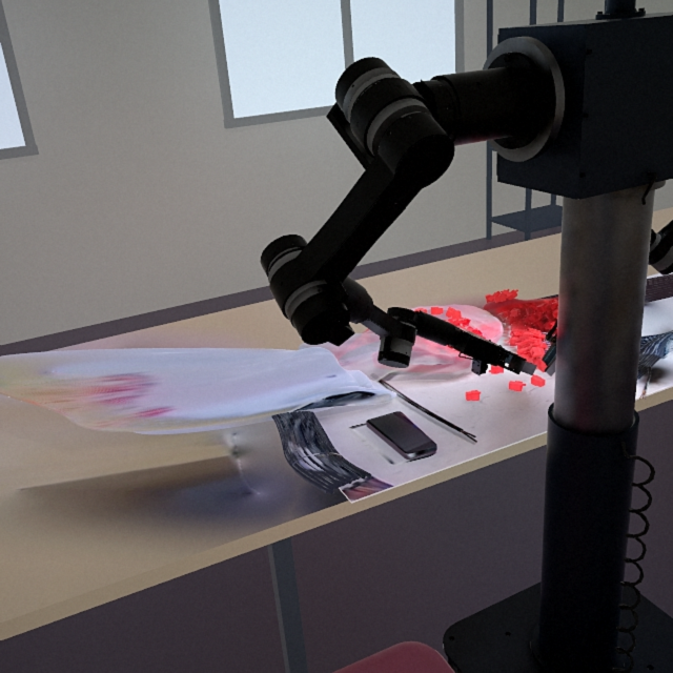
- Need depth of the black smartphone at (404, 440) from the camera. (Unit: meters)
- 1.46 m or so.
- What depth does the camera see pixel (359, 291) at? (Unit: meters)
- Depth: 1.16 m.
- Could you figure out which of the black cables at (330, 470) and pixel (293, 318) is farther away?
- My answer is the black cables at (330, 470).
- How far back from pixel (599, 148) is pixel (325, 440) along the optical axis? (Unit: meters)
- Depth difference is 0.49 m.
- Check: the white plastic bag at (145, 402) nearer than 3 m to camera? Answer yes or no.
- Yes
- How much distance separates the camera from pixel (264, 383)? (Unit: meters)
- The camera is 1.63 m from pixel (264, 383).
